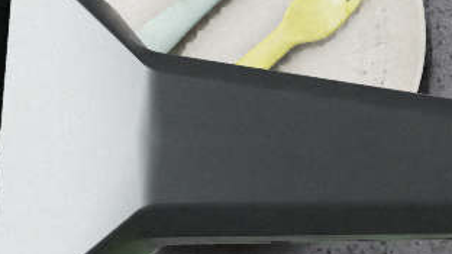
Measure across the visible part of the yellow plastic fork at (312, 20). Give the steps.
Actual size ≈ 2.5 cm
Opposite edges: (292, 0), (328, 36)
Size in the image = √((328 − 292)² + (36 − 0)²) = 51 px
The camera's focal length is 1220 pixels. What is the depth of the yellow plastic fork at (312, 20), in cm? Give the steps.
Depth = focal length × actual size / size in the image = 1220 × 2.5 / 51 = 59.8 cm
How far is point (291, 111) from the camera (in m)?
0.297
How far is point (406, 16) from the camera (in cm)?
57.3
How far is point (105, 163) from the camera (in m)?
0.292
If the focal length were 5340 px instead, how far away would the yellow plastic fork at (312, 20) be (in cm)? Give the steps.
Depth = focal length × actual size / size in the image = 5340 × 2.5 / 51 = 261.8 cm
